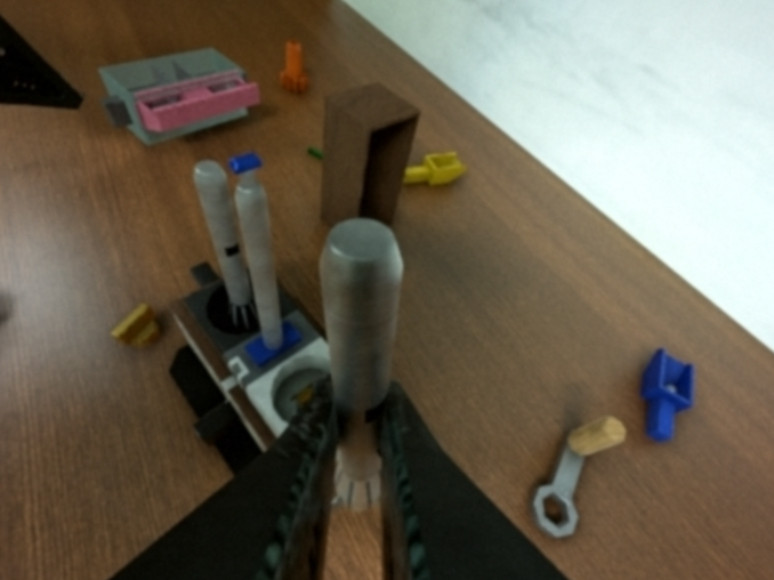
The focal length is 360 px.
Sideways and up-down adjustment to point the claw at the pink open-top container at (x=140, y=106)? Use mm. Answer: left: 230, up: 68
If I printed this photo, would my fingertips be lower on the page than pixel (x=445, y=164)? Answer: yes
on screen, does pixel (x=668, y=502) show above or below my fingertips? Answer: below
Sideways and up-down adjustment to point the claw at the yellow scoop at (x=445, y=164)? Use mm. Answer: right: 89, up: 1
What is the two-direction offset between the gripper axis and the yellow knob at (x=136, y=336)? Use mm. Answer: left: 166, down: 75
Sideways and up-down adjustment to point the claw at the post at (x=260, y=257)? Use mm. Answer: left: 41, up: 17
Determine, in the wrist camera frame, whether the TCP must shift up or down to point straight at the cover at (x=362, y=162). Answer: up
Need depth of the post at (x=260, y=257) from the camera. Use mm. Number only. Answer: 138
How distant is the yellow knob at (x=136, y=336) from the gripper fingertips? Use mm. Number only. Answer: 229
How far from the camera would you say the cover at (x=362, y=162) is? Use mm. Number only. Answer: 278
